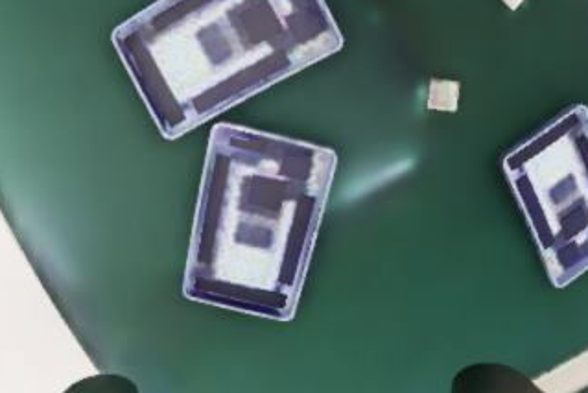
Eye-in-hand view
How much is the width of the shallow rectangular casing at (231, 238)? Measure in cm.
about 6.6 centimetres
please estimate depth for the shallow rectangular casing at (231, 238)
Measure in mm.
about 247 millimetres
